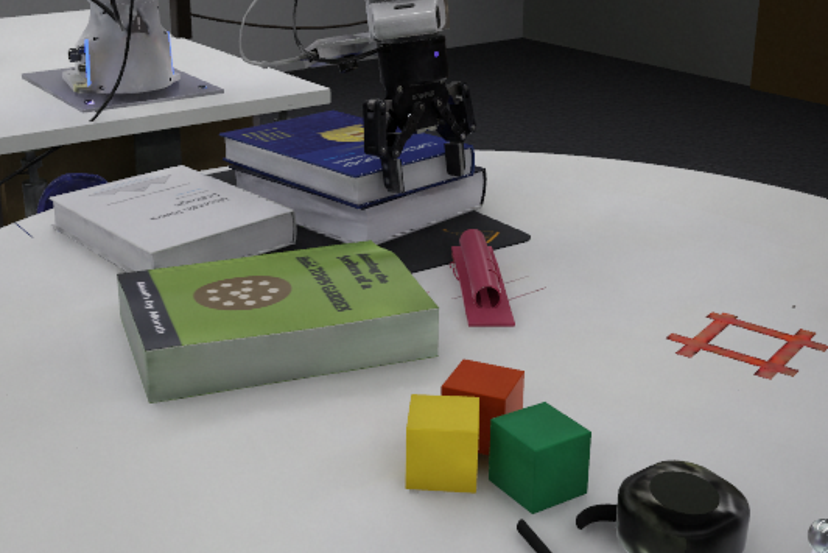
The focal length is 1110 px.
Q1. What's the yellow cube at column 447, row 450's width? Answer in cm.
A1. Approx. 4.9 centimeters.

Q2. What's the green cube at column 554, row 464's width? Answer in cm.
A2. Approx. 7.0 centimeters.

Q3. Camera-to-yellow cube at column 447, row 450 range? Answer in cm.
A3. Approx. 76.5 centimeters.

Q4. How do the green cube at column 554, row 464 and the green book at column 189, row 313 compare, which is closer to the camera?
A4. The green cube.

